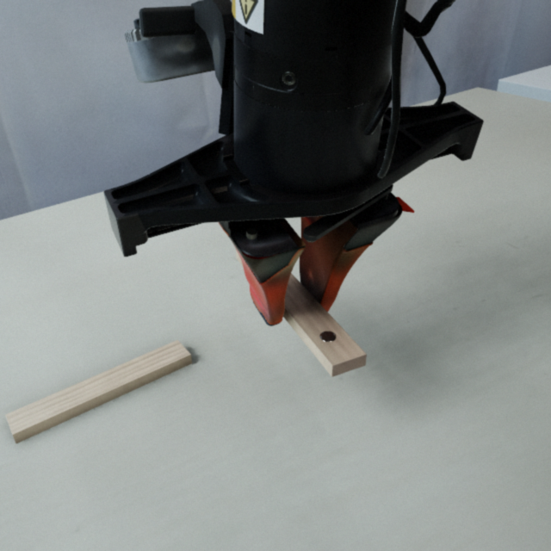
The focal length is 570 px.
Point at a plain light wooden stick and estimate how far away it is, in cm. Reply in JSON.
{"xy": [145, 366], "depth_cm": 33.5}
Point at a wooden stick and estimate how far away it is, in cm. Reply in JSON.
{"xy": [322, 333], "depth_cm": 26.5}
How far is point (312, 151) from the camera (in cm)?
20.0
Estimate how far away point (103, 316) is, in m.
0.397
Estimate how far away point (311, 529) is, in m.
0.244
